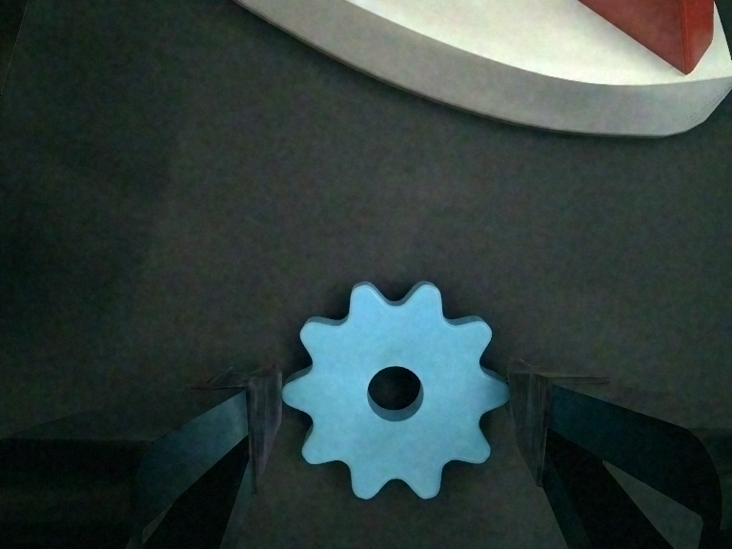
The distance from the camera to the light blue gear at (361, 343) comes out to 14.4 cm.
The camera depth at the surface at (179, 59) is 15.3 cm.
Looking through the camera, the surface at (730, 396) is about 15.9 cm away.
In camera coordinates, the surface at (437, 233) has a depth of 15.6 cm.
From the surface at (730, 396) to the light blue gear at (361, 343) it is 9.8 cm.
